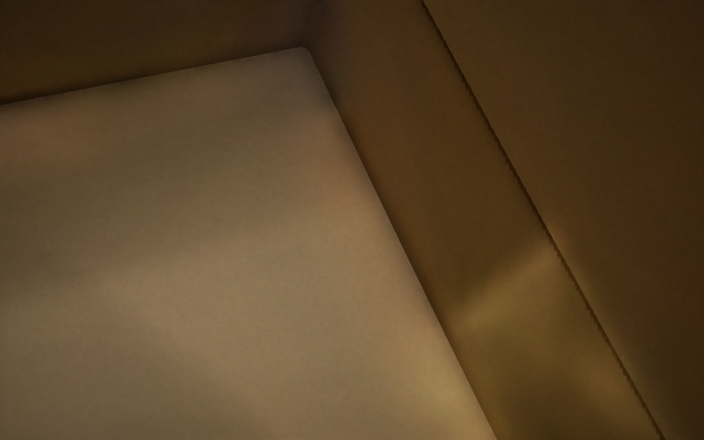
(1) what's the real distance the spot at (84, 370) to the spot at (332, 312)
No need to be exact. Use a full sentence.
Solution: The distance separating the spot at (84, 370) and the spot at (332, 312) is roughly 0.09 m.
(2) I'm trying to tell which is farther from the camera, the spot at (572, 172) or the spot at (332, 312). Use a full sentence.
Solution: Ranking the spot at (572, 172) and the spot at (332, 312) by depth, the farther comes out as the spot at (332, 312).
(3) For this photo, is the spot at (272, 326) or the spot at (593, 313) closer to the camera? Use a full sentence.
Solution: For the spot at (272, 326) versus the spot at (593, 313), closer to the camera is the spot at (593, 313).
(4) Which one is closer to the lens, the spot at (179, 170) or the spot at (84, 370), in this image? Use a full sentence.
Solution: Comparing how far the spot at (179, 170) and the spot at (84, 370) are from the camera, the nearer is the spot at (84, 370).
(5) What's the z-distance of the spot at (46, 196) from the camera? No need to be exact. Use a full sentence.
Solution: From the viewpoint of this photo, the spot at (46, 196) is 0.25 m away.
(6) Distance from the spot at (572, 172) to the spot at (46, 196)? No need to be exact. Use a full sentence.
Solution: The straight-line distance between the spot at (46, 196) and the spot at (572, 172) is 0.17 m.
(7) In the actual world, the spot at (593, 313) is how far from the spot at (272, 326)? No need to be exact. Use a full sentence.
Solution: The actual distance between the spot at (593, 313) and the spot at (272, 326) is close to 0.11 m.
